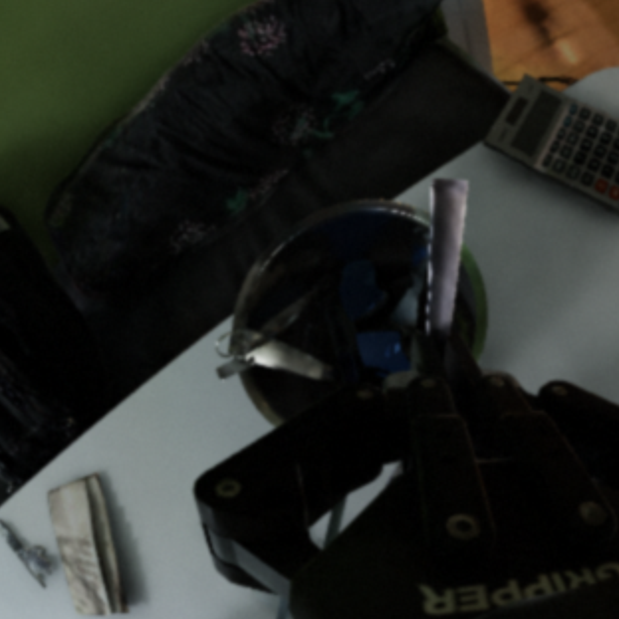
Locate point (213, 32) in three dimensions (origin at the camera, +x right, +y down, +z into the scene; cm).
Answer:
(-17.2, -46.5, 64.8)

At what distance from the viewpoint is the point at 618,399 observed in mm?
283

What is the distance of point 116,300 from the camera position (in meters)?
0.851

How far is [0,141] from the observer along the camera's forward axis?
68.7 cm

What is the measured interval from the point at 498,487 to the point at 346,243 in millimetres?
282

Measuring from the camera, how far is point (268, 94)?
26.68 inches

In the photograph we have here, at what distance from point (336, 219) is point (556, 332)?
0.644ft

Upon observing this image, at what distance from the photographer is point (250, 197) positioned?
2.469ft

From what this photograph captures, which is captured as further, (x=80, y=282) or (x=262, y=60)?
(x=80, y=282)

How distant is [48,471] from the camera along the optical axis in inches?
20.22

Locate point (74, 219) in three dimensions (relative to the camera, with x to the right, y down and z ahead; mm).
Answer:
(-425, -163, 722)

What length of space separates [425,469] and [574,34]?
5.687ft

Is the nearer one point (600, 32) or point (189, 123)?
point (189, 123)

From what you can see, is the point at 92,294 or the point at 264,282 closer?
the point at 264,282

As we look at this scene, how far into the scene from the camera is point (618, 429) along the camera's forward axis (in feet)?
0.305

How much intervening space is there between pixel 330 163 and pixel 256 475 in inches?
27.54

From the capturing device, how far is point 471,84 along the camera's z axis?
2.205ft
